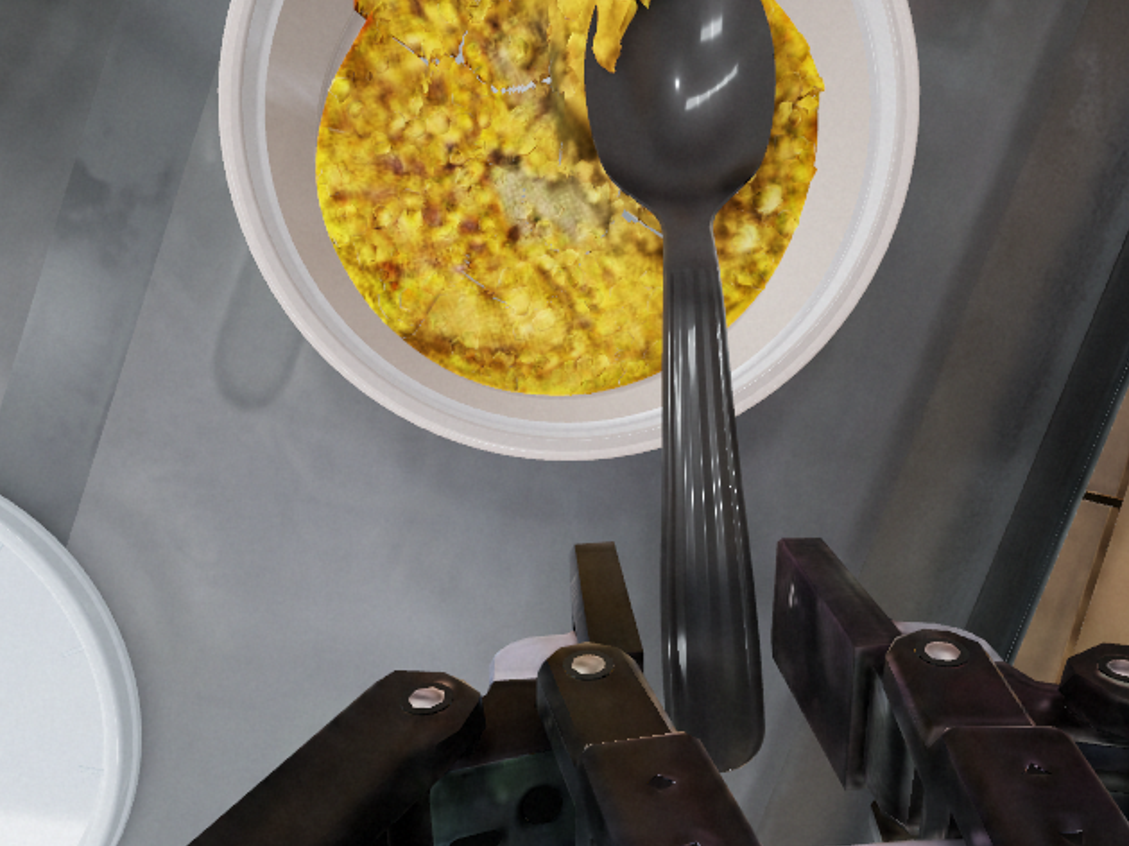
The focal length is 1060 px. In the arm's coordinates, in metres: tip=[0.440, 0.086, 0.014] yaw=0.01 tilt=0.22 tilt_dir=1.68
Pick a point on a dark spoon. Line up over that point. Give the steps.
Dark spoon: at (708, 95)
Where the gripper would land: (687, 586)
Gap right in the picture ≈ 0.011 m
Gap up in the picture ≈ 0.087 m
Picture right, in the arm's axes = (cos(yaw), sin(yaw)) = (cos(0.01), sin(0.01)) = (1.000, 0.010)
Picture up, in the arm's axes = (-sin(yaw), cos(yaw)) = (-0.010, 1.000)
Move = gap right · picture right + gap up · picture up = 0.011 · (1.000, 0.010) + 0.087 · (-0.010, 1.000) = (0.010, 0.087) m
New position = tip + move = (0.440, 0.086) + (0.010, 0.087) = (0.450, 0.173) m
Length of the move = √(0.010² + 0.087²) = 0.088 m
Lined up before the move (within 0.02 m)? 0.088 ≥ 0.02, so no
